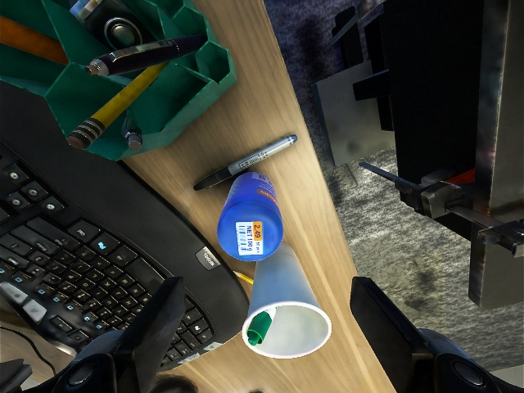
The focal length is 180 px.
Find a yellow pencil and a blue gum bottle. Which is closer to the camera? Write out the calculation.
Yellow pencil: pixel (100, 117), depth ~ 9.4 cm
Blue gum bottle: pixel (246, 213), depth ~ 13.6 cm
Comparison: 9.4 < 13.6
Closer to the camera: yellow pencil
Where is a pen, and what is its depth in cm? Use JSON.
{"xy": [113, 65], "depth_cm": 8.4}
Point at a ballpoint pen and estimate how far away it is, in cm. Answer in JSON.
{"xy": [131, 138], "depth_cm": 10.4}
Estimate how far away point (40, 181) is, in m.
0.19
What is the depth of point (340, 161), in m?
0.88
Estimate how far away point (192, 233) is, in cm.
24.2
